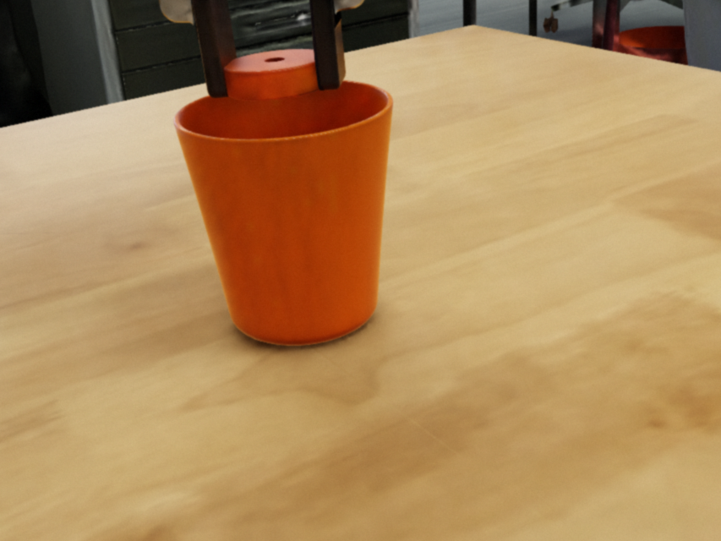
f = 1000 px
The spot at column 614, row 174 and the spot at column 401, row 434: which of them is farther from the lens? Reply in plain English. Answer: I'd go with the spot at column 614, row 174.
closer to camera: the orange cup at pixel column 320, row 160 or the spot at column 554, row 46? Reply in plain English. Answer: Pretty sure it's the orange cup at pixel column 320, row 160.
Please report the distance between the lens and the orange disc at pixel column 248, row 78. Reply in plain English. Answer: The orange disc at pixel column 248, row 78 sits about 33.5 centimeters away.
50 centimeters — is the spot at column 39, row 396 closer than that to the camera? Reply YES or NO. Answer: YES
